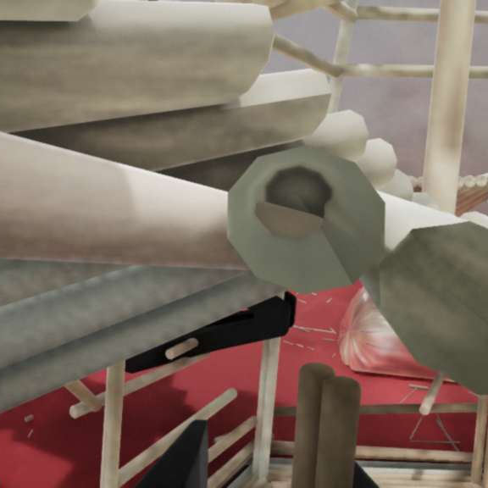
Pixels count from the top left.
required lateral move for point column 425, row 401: right
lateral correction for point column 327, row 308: right
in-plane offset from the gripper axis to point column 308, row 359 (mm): 37 right, 122 down
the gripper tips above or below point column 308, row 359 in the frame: below
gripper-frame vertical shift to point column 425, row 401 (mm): 76 down
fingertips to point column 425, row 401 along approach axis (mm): 117
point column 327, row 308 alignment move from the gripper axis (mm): 58 right, 116 down
